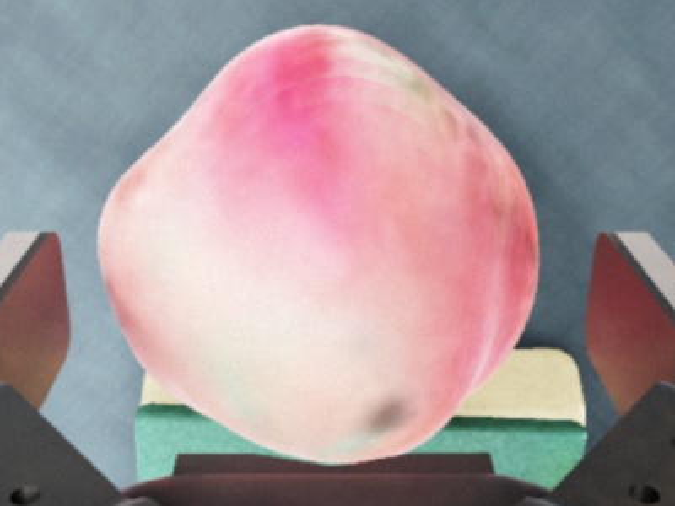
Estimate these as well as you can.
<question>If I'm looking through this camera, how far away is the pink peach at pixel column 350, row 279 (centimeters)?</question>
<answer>about 12.3 centimetres</answer>
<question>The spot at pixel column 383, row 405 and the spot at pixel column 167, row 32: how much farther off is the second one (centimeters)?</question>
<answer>about 5.7 centimetres</answer>
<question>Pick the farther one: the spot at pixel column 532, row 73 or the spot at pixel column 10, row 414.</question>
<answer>the spot at pixel column 532, row 73</answer>
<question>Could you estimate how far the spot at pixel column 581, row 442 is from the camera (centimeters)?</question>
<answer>about 19.2 centimetres</answer>
